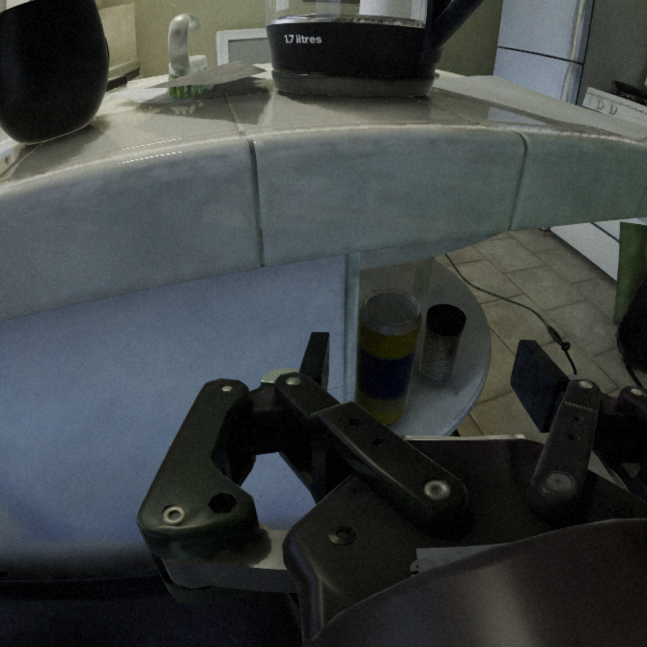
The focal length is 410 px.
The depth of point (571, 529) is 3.9 cm.
Seen from the camera, the white paper towel sheet located at (148, 97) lies at a depth of 33.3 cm.
Out of the dark mug located at (33, 53) and the yellow blue cylinder located at (381, 354), the one further from the camera is the yellow blue cylinder.
The range from the camera to point (283, 236) is 19.8 cm.
The distance between the lens and point (365, 441) is 8.6 cm.
The distance from the camera to point (198, 387) comes out to 25.8 cm.
